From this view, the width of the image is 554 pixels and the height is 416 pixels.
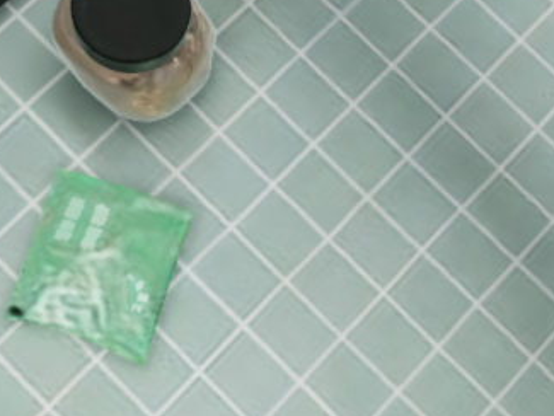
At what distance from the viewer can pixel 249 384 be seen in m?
0.56

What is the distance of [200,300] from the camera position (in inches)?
22.29

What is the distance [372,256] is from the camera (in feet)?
1.93

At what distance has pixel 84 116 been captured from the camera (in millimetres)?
575

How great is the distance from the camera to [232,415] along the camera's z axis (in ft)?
1.83

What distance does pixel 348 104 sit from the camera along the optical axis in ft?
1.98

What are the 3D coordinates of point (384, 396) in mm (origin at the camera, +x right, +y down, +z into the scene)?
(64, 113, 573)

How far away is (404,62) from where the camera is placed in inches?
24.19

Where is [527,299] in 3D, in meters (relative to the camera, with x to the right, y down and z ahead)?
(0.156, 0.057, 0.598)

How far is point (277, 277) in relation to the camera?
1.890ft

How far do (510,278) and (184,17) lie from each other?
26.2 cm

